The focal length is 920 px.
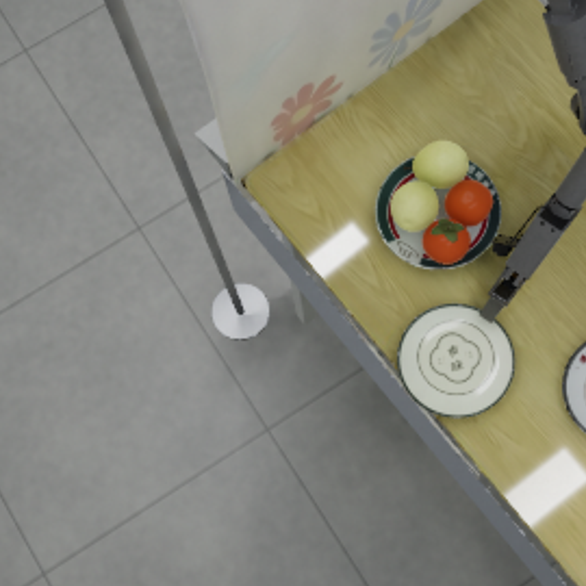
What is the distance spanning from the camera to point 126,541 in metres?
2.086

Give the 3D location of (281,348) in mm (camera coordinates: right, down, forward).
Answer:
(-28, 133, 2197)

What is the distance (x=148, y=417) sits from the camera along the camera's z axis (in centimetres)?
216.6

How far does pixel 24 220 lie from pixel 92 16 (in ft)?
1.942

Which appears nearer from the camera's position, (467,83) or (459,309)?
(459,309)

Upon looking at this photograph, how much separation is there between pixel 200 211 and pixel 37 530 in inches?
37.79

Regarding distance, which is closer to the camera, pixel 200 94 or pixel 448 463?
pixel 448 463

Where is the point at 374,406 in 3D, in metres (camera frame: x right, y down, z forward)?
(0.190, 0.267, 2.144)

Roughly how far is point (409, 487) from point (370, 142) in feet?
2.948

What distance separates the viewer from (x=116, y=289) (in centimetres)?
226.2

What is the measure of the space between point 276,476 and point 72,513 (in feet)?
1.564

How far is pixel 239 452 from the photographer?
213.0 cm

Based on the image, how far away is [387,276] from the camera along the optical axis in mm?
1460

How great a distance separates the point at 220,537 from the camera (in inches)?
81.79

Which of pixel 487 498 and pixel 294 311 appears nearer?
pixel 487 498

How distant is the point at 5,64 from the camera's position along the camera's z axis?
8.071 feet

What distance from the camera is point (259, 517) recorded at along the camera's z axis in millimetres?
2085
